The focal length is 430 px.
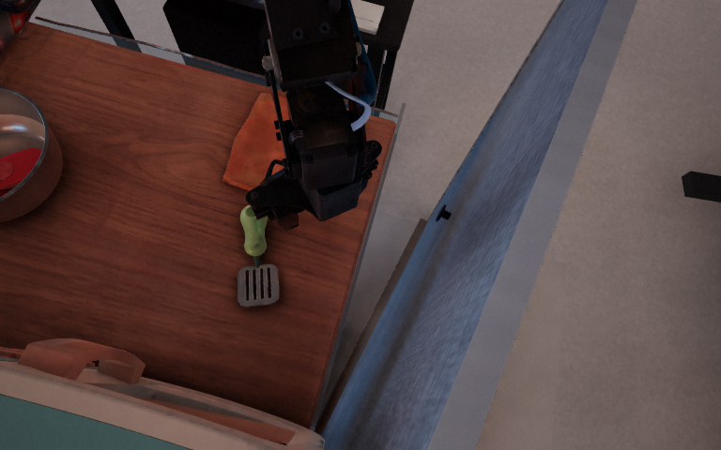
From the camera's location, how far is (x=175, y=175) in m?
0.394

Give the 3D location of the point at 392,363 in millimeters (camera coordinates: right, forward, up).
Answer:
(28, 366, -118)

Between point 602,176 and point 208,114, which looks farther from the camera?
point 602,176

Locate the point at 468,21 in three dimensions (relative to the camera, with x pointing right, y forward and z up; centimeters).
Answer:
(37.3, 147.9, 70.2)

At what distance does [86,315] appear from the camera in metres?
0.343

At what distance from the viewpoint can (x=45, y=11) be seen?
1.340 m

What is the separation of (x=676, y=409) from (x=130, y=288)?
1263 millimetres

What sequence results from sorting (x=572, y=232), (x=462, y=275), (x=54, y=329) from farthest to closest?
(x=572, y=232) > (x=54, y=329) > (x=462, y=275)

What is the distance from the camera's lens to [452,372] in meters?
0.170

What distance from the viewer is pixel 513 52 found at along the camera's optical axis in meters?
1.443

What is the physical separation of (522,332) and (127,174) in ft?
3.265

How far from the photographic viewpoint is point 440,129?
51.33 inches

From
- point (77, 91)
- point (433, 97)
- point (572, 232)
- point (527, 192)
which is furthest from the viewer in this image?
point (433, 97)

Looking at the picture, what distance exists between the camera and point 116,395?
0.195 m

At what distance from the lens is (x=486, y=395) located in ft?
0.528

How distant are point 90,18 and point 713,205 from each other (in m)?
1.990

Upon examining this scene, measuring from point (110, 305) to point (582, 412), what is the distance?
1.082 metres

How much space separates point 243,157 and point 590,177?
3.924 ft

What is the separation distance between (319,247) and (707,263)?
131.6cm

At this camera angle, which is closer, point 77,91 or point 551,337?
point 77,91

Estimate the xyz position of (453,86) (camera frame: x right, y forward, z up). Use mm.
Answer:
(297, 1369, 441)

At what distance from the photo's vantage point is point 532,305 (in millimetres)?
1125

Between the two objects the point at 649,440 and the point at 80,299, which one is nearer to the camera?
the point at 80,299
